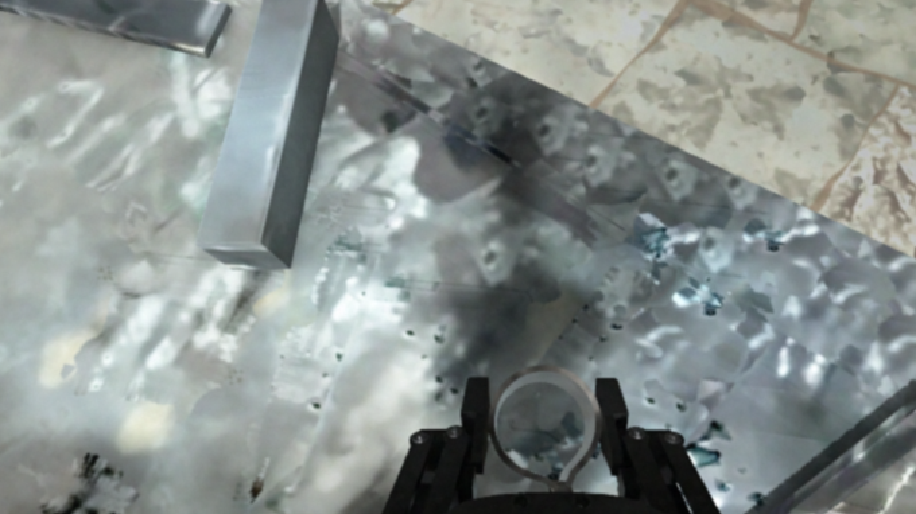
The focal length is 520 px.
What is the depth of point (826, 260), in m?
0.317
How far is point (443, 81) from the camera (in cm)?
35.1
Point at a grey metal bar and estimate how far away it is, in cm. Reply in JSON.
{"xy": [909, 423], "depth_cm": 27.5}
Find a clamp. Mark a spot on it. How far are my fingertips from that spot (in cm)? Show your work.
Where the fingertips would meet: pixel (542, 399), depth ≈ 18.4 cm
Clamp: pixel (562, 381), depth ≈ 18.6 cm
Forward = object depth - fingertip depth = 18.6 - 18.4 = 0.2 cm
Right of the fingertips ≈ 0.7 cm
Down from the fingertips ≈ -0.6 cm
Distance = √(forward² + right² + down²) = √(0.2² + 0.7² + (-0.6)²) = 0.9 cm
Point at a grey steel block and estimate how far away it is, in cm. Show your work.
Location: (305, 57)
Opposite edges: (229, 121), (317, 140)
Size in the image = √((317 - 229)² + (140 - 121)²) = 90 px
Actual size ≈ 5.1 cm
Depth = focal length · actual size / size in the image = 520 · 5.1 / 90 = 29.5 cm
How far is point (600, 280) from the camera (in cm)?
31.3
